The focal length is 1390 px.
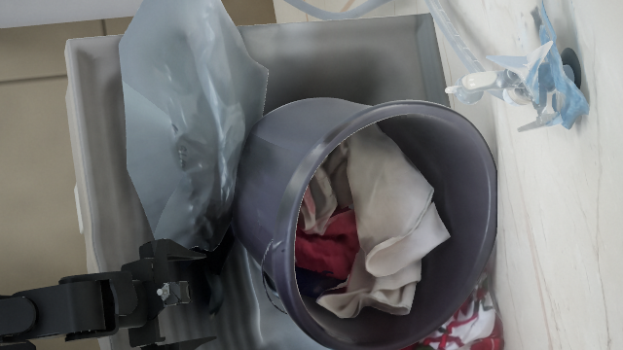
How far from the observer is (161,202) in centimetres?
177.4

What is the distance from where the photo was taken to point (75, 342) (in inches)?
102.29

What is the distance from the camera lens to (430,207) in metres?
1.81

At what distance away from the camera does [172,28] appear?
178.7 centimetres

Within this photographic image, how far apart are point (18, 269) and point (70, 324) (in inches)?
40.67

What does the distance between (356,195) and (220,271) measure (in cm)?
20.6

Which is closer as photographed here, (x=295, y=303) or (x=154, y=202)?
(x=295, y=303)

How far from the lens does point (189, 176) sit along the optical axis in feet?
5.77

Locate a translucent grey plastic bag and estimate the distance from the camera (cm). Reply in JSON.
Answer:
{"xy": [202, 60], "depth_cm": 176.6}

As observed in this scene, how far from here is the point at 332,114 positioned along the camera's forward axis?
67.20 inches

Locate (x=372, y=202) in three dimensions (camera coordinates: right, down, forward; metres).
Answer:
(0.079, 0.036, 1.818)

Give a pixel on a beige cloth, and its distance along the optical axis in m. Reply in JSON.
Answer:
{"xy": [397, 194], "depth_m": 1.812}

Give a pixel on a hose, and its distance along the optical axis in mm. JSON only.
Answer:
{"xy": [465, 58], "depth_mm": 1693}

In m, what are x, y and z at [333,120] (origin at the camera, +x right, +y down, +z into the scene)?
(0.026, -0.066, 1.682)

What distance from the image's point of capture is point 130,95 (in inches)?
70.10

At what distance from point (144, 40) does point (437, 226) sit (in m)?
0.45

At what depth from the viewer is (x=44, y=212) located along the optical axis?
2.63 meters

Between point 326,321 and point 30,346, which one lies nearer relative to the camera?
point 326,321

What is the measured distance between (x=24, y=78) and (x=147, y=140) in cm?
97.2

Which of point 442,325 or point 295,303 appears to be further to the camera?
point 442,325
